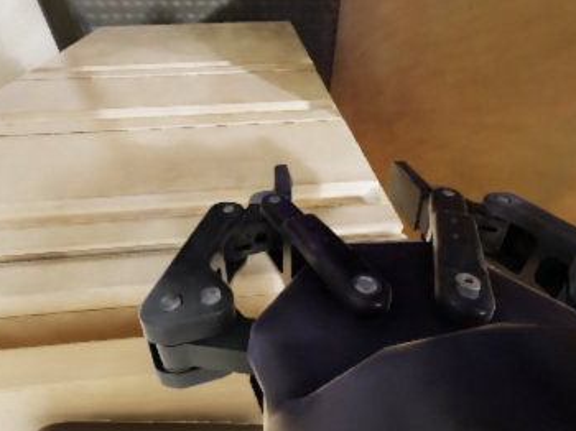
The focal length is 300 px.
Please say distance from gripper finger tip until the cabinet drawer at 214,56.
1: 351 millimeters
2: 1617 millimeters
3: 753 millimeters
4: 3473 millimeters
1

In this picture, how far from the camera is the point at 483,92?
1: 244 millimeters
2: 164 millimeters
3: 110 millimeters
4: 362 millimeters
1

Does the point at 252,134 appear on the left or right relative to the tool tip?
1: right
2: left
2

What's the approach-axis offset to the point at 389,79 from the fingertips?
1: 274 millimeters
2: 154 millimeters
1

